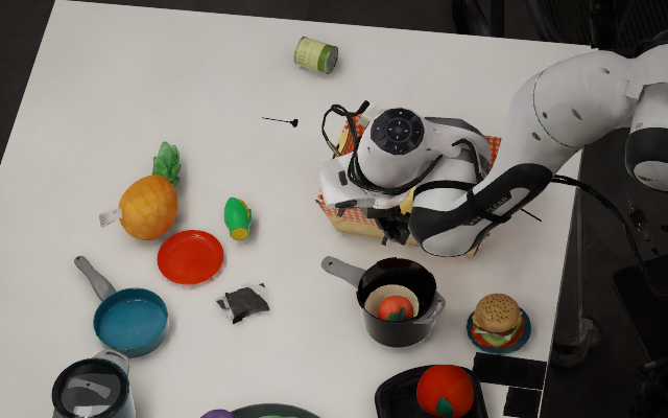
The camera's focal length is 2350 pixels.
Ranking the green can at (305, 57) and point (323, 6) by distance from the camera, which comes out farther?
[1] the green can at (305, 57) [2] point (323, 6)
2
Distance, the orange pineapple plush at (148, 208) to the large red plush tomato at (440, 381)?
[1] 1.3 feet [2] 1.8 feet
2
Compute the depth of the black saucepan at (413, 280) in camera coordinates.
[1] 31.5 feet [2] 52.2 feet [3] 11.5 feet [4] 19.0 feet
3
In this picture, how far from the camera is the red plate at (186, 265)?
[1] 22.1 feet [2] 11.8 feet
2
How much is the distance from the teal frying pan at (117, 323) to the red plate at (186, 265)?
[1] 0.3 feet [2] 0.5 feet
2
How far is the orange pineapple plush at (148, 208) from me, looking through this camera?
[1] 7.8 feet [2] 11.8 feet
2
